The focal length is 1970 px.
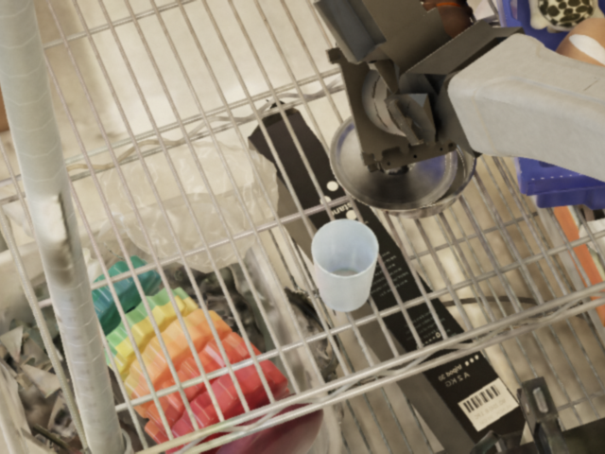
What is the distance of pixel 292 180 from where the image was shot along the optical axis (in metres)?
2.103

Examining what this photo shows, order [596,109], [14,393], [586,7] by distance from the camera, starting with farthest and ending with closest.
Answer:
[14,393], [586,7], [596,109]

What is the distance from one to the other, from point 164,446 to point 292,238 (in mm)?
789

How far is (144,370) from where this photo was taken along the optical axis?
57.95 inches

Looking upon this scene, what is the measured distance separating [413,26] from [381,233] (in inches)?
31.39

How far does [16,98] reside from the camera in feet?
3.352

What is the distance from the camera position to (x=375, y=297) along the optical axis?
2.033 metres

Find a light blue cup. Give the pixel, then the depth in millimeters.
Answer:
[346,258], 1498 millimeters

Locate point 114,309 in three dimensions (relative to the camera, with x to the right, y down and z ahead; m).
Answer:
(-0.183, 0.081, 1.923)

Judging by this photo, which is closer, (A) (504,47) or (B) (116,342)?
(A) (504,47)

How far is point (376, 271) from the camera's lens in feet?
6.718

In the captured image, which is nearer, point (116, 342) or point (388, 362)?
point (388, 362)

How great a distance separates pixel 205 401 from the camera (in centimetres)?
184.0

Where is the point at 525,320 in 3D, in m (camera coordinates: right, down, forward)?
(0.169, 0.071, 1.496)

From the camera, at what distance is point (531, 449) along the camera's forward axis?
4.580 feet

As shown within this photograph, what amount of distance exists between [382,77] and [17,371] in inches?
33.63

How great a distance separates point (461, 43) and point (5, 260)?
2.984ft

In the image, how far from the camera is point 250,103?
1.591 m
